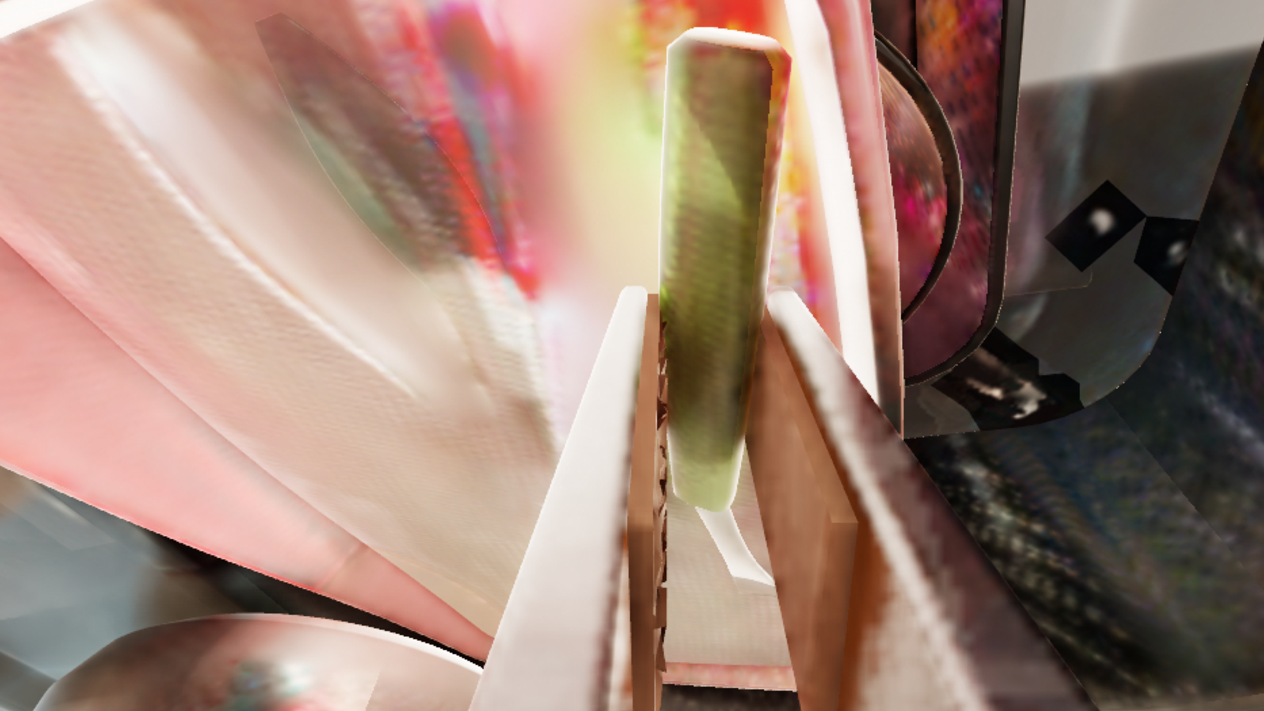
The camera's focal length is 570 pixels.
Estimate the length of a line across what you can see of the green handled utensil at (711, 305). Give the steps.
Physical size ≈ 1.5 cm
Edges: (658, 303), (764, 307)
Size in pixels = √((764 - 658)² + (307 - 303)²) = 106 px
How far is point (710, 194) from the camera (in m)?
0.065
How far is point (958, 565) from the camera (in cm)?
3.8
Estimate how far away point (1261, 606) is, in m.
0.170
